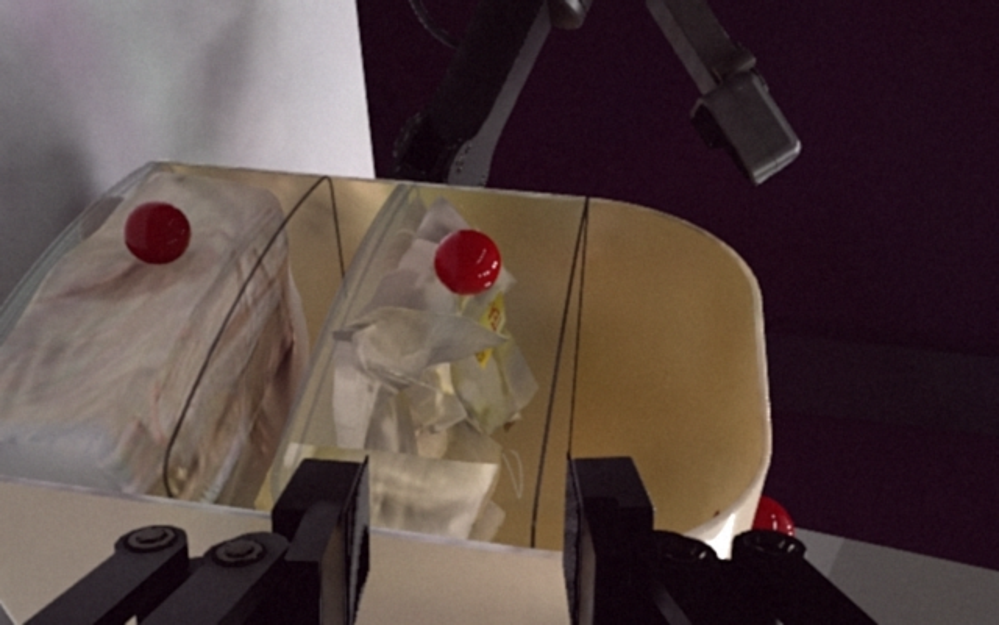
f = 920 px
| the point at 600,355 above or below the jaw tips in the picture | Above |
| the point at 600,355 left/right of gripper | Right |
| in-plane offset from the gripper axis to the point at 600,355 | Right: 0.040 m and down: 0.033 m |
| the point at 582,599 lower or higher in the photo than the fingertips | Lower |
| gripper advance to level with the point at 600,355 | 0.192 m |
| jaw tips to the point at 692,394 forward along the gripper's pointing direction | 0.173 m |
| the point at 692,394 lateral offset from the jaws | Right: 0.068 m |
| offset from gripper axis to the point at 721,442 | Right: 0.074 m and down: 0.050 m |
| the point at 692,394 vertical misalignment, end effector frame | Down: 0.041 m |
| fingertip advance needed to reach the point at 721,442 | 0.153 m |
